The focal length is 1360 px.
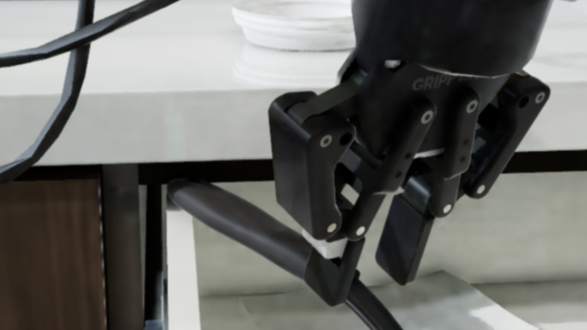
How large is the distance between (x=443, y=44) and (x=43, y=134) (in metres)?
0.148

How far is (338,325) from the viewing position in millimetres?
754

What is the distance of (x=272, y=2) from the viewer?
2.668ft

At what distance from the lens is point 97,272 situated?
0.693m

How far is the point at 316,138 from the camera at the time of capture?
50.3cm

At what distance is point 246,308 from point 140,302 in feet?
0.247

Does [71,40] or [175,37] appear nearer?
[71,40]

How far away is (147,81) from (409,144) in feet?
0.623

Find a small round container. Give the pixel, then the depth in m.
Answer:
[323, 15], 0.816 m

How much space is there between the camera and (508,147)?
588mm

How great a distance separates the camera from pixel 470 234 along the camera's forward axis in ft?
2.650

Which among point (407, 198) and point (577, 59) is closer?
point (407, 198)

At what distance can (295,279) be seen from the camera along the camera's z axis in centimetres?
80.6

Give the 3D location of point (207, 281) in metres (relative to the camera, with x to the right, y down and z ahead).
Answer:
(-0.051, 0.069, 0.801)

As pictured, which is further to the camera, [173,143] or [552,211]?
[552,211]

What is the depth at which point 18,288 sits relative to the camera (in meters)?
0.691

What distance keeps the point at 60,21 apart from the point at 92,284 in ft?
0.689

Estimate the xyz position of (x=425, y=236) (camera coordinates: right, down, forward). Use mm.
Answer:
(58, 31, 593)
